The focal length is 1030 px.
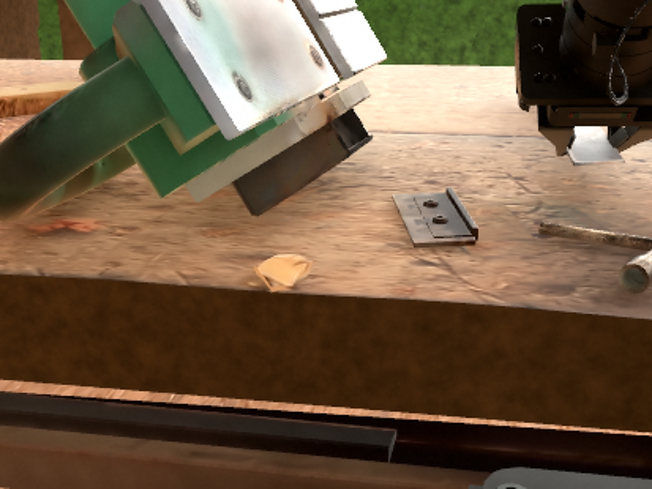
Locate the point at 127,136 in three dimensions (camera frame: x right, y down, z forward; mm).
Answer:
(-91, -50, 477)

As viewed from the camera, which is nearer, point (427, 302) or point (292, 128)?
point (427, 302)

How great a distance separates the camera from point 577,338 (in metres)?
0.454

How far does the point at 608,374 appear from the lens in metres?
0.456

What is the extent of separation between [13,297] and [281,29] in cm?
20.4

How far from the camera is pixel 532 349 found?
1.509 feet

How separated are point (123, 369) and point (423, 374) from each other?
14.9 cm

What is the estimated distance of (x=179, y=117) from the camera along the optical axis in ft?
1.517

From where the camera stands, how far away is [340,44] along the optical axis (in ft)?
2.155

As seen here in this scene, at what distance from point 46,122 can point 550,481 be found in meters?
0.301

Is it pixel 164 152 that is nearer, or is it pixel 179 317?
pixel 179 317

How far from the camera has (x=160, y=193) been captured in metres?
0.557

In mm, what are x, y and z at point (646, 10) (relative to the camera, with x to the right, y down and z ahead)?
(155, -114, 501)

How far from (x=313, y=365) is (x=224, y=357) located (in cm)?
4.4

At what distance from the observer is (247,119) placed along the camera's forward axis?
469 millimetres

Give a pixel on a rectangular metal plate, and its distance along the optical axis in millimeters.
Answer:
(430, 216), 569 millimeters

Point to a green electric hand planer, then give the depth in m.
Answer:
(172,97), 0.461 m

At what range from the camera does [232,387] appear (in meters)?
0.500

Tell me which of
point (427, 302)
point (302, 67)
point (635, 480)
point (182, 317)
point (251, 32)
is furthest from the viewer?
point (302, 67)
